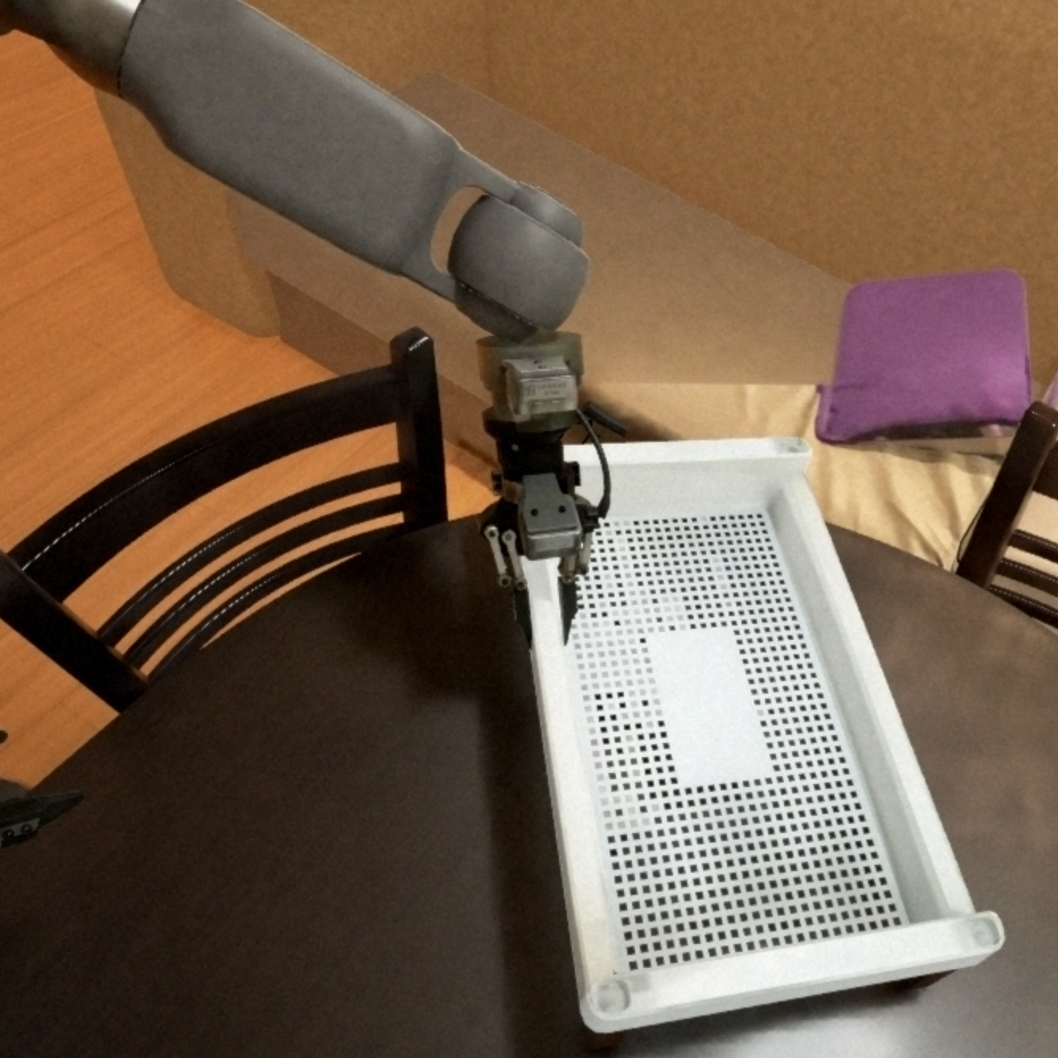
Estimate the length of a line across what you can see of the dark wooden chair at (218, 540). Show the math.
Physical size ≈ 40.1 cm
Edge pixels: (23, 637), (441, 431)
Size in pixels = √((441 - 23)² + (637 - 431)²) = 466 px
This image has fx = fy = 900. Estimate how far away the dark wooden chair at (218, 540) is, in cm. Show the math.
Distance from the camera = focal length × physical size / size in pixels = 900 × 40.1 / 466 = 77.4 cm
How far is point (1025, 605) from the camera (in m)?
1.02
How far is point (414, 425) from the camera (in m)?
0.88
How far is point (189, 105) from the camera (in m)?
0.52
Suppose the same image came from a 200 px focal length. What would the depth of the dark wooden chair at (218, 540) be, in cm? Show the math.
Distance from the camera = focal length × physical size / size in pixels = 200 × 40.1 / 466 = 17.2 cm
